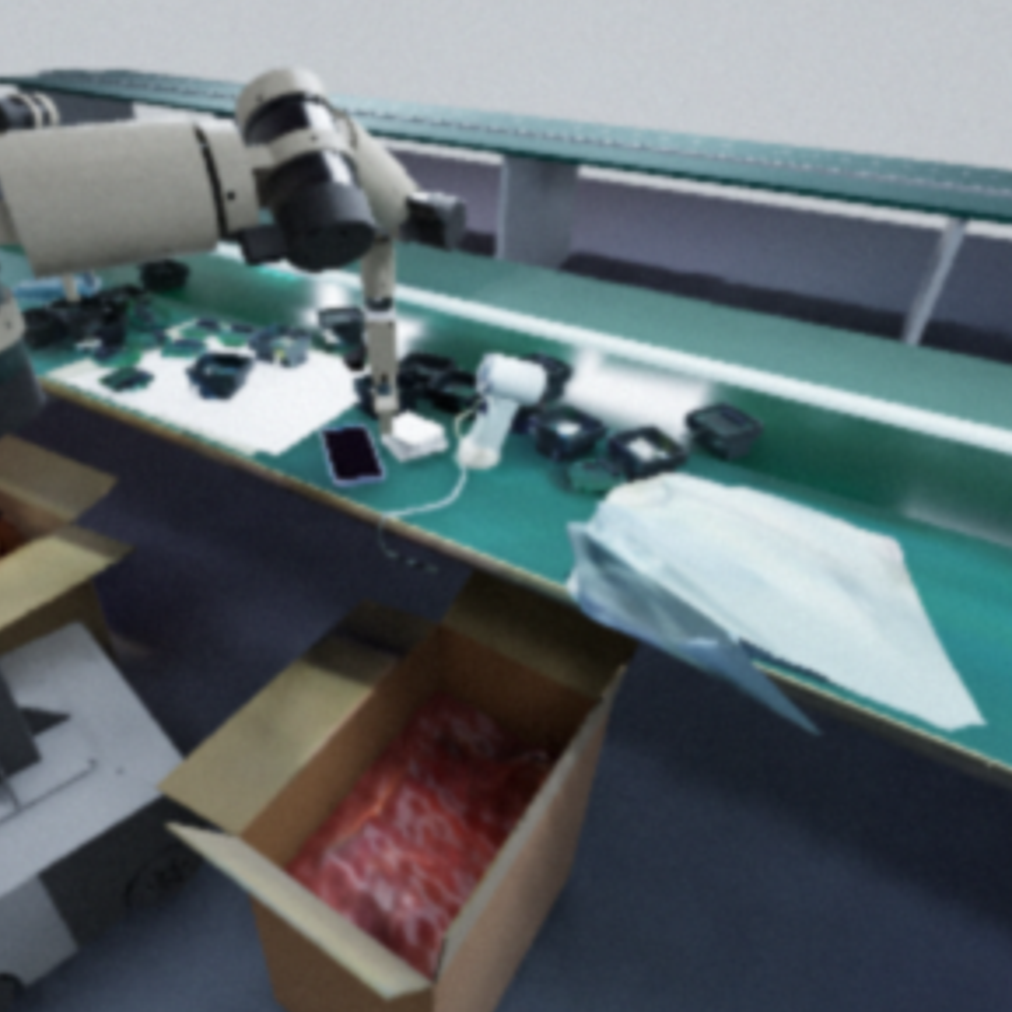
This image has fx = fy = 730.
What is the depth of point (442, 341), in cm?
153.9
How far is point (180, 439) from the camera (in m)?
1.196
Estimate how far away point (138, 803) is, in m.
1.175
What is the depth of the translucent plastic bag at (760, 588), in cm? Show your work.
Actual span ≈ 43.4 cm
Edges: (599, 504), (969, 696)
Span in pixels = √((969 − 599)² + (696 − 504)²) = 417 px
Distance = focal length × actual span ÷ span in pixels = 730 × 43.4 ÷ 417 = 76.0 cm
